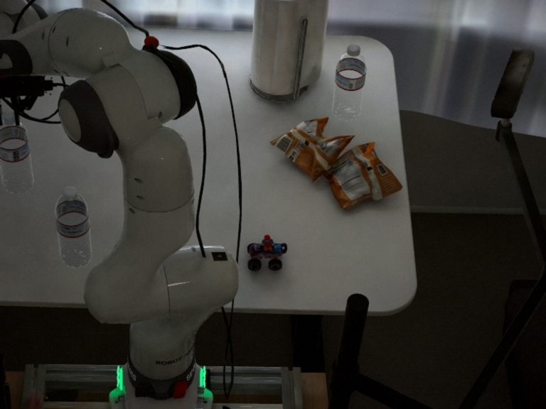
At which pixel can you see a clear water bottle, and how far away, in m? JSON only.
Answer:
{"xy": [19, 152], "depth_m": 2.661}

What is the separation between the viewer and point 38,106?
2963 mm

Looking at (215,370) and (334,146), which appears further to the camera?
(334,146)

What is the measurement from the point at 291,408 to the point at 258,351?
0.961 meters

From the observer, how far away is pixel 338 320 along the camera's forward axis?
355.4 centimetres

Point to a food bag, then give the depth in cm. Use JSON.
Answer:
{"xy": [315, 150], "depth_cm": 285.3}

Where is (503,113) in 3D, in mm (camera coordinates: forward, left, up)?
(2251, -380, 150)

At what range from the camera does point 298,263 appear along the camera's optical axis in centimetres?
271.7

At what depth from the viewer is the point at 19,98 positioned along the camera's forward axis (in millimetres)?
2609

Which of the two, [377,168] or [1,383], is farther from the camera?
[377,168]

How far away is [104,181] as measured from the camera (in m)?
2.832

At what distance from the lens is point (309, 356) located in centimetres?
341.6

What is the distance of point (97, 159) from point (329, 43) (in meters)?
0.634

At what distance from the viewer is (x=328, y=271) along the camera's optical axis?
106.64 inches

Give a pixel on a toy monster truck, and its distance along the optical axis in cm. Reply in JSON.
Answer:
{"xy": [257, 249], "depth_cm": 267.9}

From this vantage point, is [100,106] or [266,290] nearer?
[100,106]

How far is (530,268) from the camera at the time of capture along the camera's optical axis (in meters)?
3.706

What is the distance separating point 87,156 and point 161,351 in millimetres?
714

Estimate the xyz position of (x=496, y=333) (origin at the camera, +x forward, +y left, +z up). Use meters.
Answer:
(3.556, -0.581, -0.335)

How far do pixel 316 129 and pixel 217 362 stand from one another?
826 millimetres
